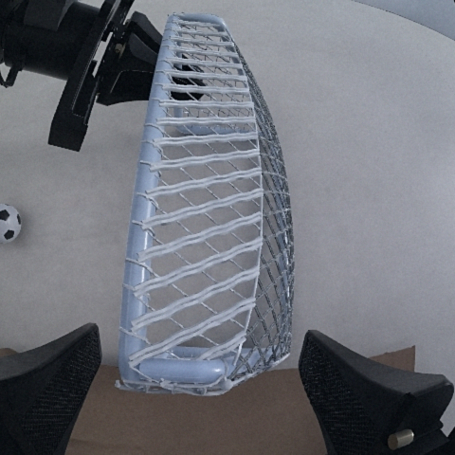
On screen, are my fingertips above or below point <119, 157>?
below

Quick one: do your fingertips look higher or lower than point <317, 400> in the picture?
higher

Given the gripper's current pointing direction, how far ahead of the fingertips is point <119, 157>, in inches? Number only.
5.4

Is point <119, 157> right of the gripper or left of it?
left

